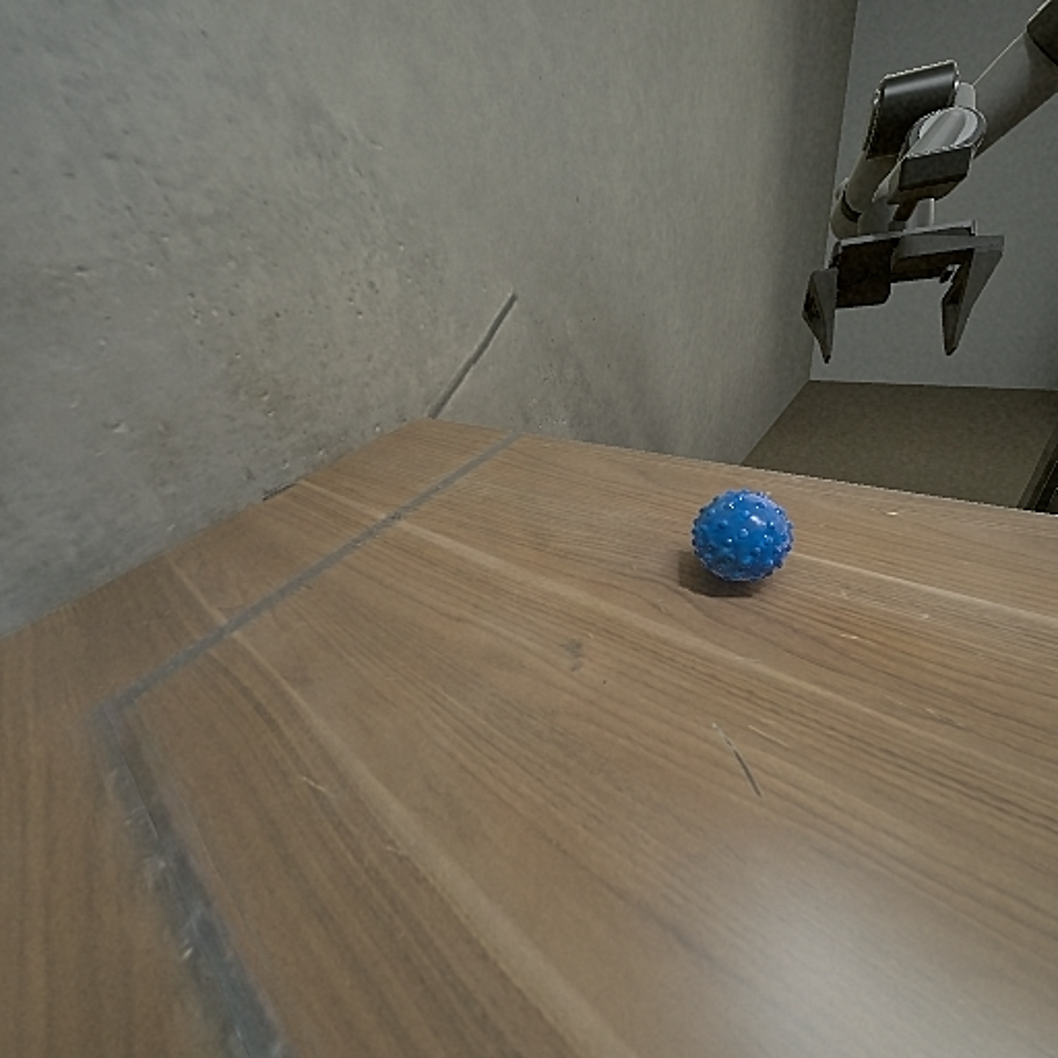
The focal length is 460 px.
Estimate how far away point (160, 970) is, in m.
0.20
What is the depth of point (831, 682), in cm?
24.5
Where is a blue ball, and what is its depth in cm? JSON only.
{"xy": [740, 542], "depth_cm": 28.2}
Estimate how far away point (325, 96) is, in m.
0.55
